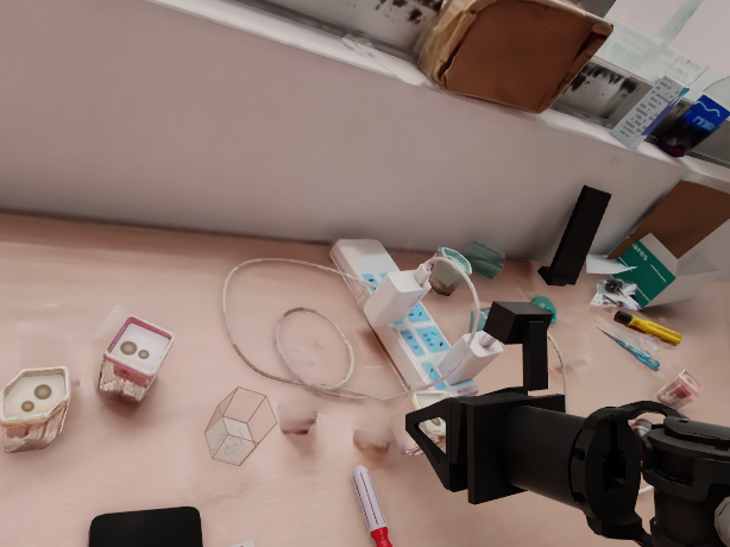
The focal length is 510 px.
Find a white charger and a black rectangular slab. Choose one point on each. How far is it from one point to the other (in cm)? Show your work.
White charger: pixel (379, 305), depth ≈ 52.5 cm
Black rectangular slab: pixel (572, 243), depth ≈ 80.4 cm
Offset in the image plane ≈ 34.9 cm
Depth offset = 80.4 − 52.5 = 27.9 cm
Straight-line distance = √(offset in the image plane² + depth offset²) = √(34.9² + 27.9²) = 44.7 cm
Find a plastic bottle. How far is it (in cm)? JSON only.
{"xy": [729, 98], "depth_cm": 78.6}
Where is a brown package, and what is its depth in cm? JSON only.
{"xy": [479, 60], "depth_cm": 56.8}
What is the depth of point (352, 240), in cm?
63.4
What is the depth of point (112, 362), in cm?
36.0
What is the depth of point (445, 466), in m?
0.37
